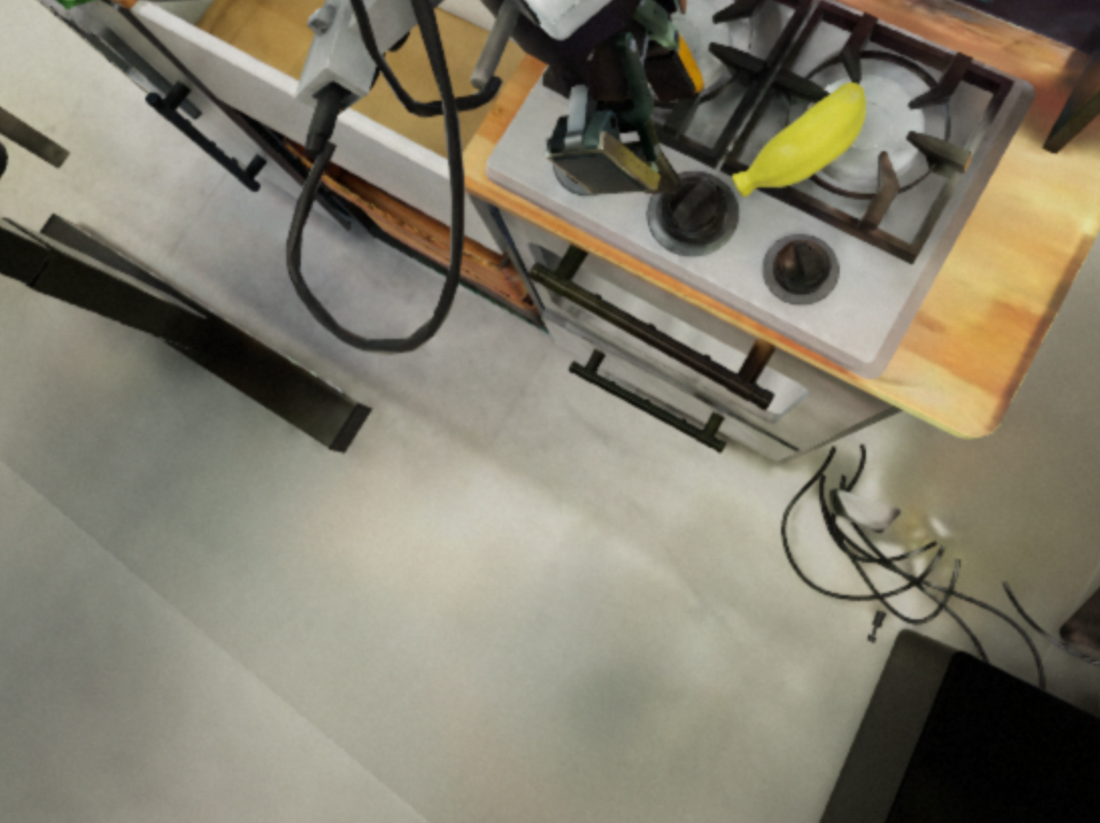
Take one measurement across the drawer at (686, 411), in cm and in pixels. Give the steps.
Actual size ≈ 33.3 cm
Endpoints: (553, 338), (776, 461)
Size in the image = √((776 − 553)² + (461 − 338)²) = 255 px
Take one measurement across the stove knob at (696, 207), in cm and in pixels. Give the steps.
Actual size ≈ 4.4 cm
Endpoints: (669, 235), (718, 186)
Size in the image = √((718 − 669)² + (235 − 186)²) = 69 px
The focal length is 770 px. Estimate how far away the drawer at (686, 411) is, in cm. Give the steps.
Depth = focal length × actual size ÷ size in the image = 770 × 33.3 ÷ 255 = 100.6 cm
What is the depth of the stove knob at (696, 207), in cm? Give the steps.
Depth = focal length × actual size ÷ size in the image = 770 × 4.4 ÷ 69 = 49.1 cm
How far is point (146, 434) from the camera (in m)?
1.164
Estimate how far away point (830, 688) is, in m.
0.974
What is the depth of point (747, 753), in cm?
97.1
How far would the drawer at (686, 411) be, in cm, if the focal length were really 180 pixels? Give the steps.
Depth = focal length × actual size ÷ size in the image = 180 × 33.3 ÷ 255 = 23.5 cm
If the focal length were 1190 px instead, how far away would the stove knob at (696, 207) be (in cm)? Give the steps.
Depth = focal length × actual size ÷ size in the image = 1190 × 4.4 ÷ 69 = 75.9 cm
